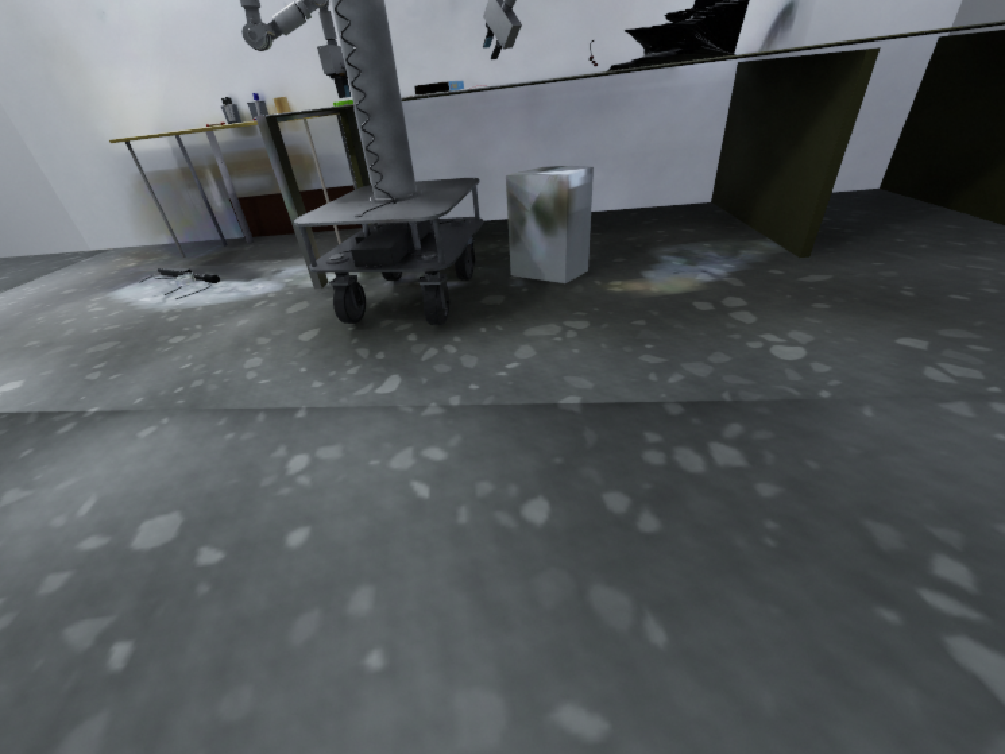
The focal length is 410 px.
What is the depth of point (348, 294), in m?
1.528
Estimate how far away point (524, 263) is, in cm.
179.9
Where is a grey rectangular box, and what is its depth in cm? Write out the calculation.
Pixel: (564, 225)
Endpoints: (549, 167), (549, 281)
Apparent span = 281 - 167 = 114 px
Real span ≈ 45.0 cm
Depth = focal length * real span / apparent span = 410 * 45.0 / 114 = 161.8 cm
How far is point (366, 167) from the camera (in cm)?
258.5
